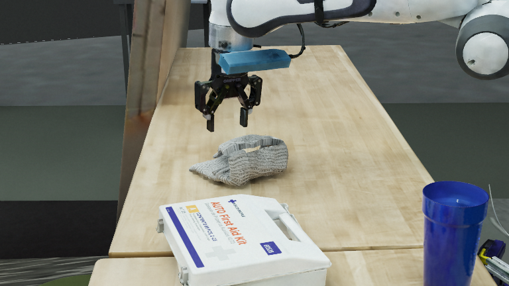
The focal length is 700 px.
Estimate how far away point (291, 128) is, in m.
1.69
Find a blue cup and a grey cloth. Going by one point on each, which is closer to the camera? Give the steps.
Blue cup: pixel (446, 214), depth ≈ 92.9 cm
Grey cloth: pixel (247, 164), depth ≈ 134.3 cm
Comparison: 92.9 < 134.3
Closer to the camera: blue cup
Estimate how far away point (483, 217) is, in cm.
93.9
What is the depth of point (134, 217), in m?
1.24
